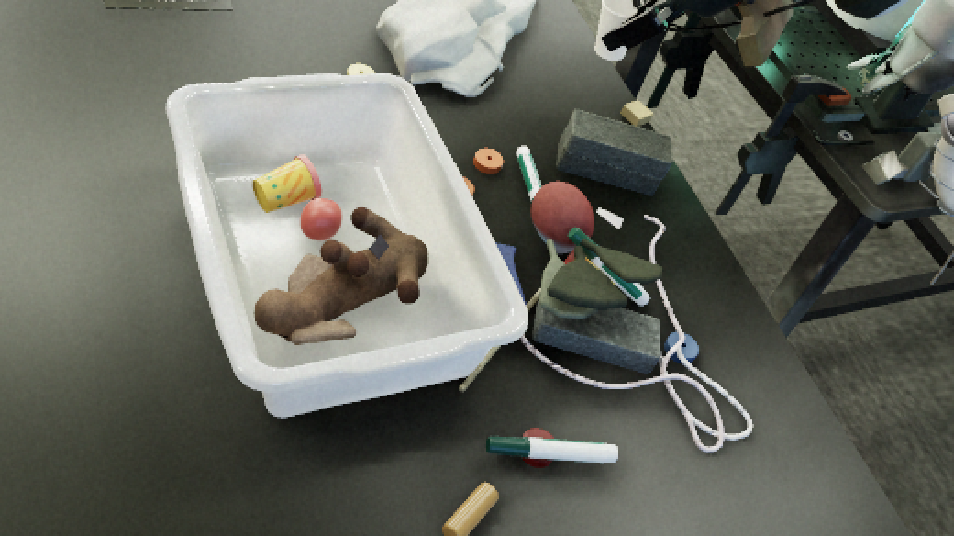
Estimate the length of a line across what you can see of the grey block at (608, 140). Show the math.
True span ≈ 13.4 cm
Edges: (567, 129), (673, 159)
Span in the image = √((673 - 567)² + (159 - 129)²) = 110 px
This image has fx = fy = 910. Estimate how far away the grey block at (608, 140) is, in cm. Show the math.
Depth = focal length × true span / span in the image = 910 × 13.4 / 110 = 110.9 cm
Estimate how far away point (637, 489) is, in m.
0.84
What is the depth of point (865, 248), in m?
2.37
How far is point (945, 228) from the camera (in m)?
2.52
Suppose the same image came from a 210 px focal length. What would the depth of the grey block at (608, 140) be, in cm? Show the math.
Depth = focal length × true span / span in the image = 210 × 13.4 / 110 = 25.6 cm
